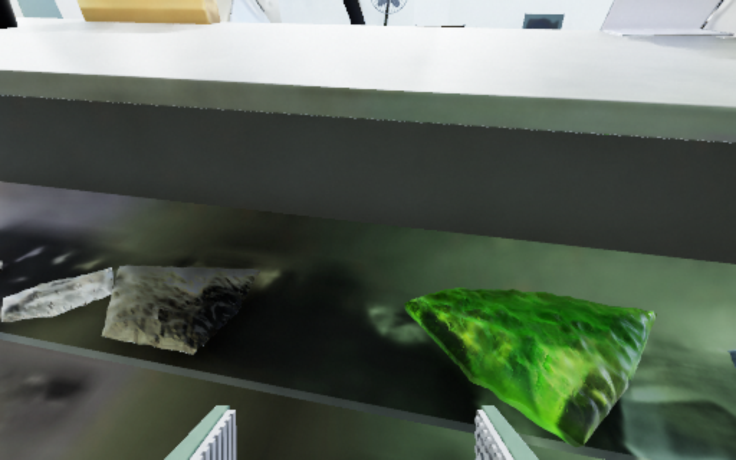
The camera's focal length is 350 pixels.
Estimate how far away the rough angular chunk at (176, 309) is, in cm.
45.5
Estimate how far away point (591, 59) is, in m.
0.276
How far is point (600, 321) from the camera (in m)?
0.350
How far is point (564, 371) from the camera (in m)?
0.294
